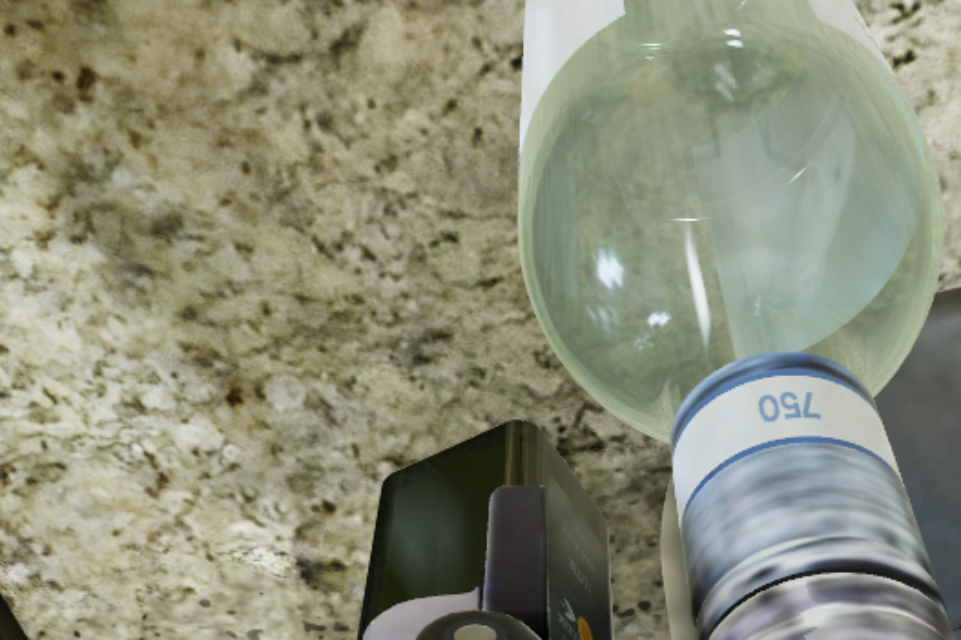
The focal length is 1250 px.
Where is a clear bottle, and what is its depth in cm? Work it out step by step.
Pixel: (666, 128)
Edge pixels: (545, 334), (920, 329)
Size in pixels = sqrt((920 - 545)^2 + (334 - 329)^2) = 375 px
True size: about 6.1 cm
Distance from the camera = focal length * true size / size in pixels = 1250 * 6.1 / 375 = 20.3 cm
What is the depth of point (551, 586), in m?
0.42
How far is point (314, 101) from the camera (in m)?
0.40
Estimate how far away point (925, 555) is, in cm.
14.7
